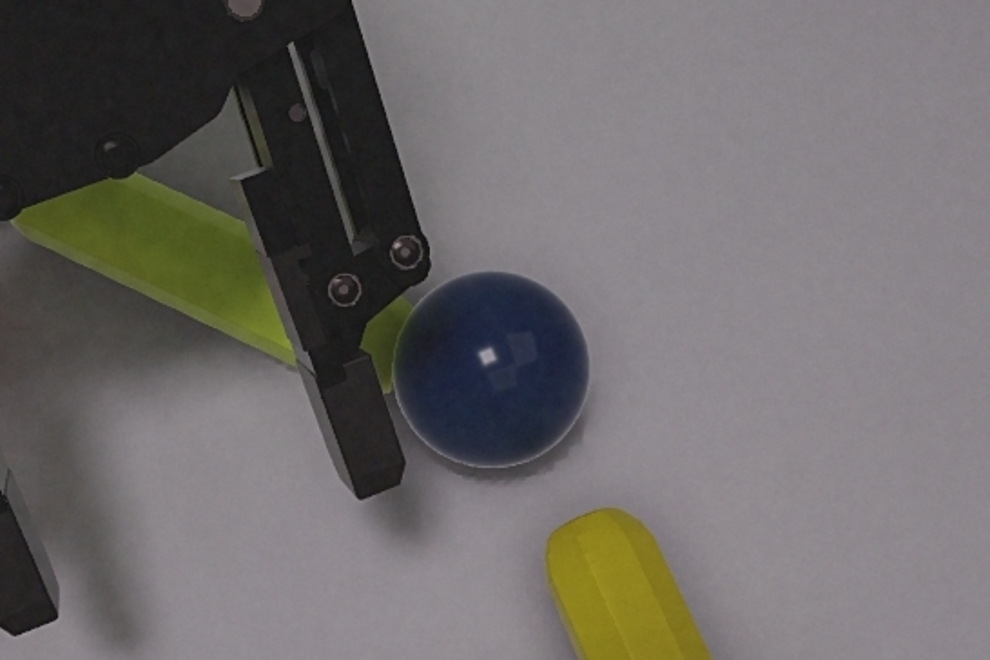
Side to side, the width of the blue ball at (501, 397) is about 3.3 cm.
